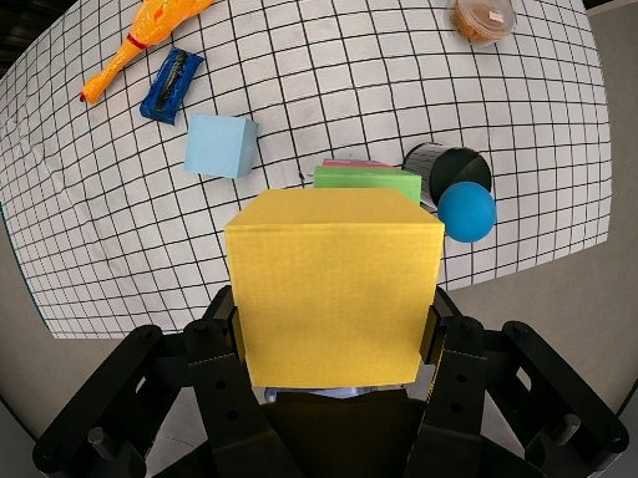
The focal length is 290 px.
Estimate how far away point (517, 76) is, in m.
0.325
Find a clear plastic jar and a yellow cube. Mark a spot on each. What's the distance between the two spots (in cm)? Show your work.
Clear plastic jar: at (469, 31), depth ≈ 28.3 cm
Yellow cube: at (324, 283), depth ≈ 9.2 cm
Difference across the image ≈ 35.9 cm
Depth difference = 28.3 - 9.2 = 19.1 cm
Total distance = √(difference across the image² + depth difference²) = √(35.9² + 19.1²) = 40.7 cm
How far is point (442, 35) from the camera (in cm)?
31.5
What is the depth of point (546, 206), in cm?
38.9
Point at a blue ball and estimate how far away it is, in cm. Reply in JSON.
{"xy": [470, 207], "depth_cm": 23.7}
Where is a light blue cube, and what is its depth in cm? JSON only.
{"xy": [207, 152], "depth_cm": 30.7}
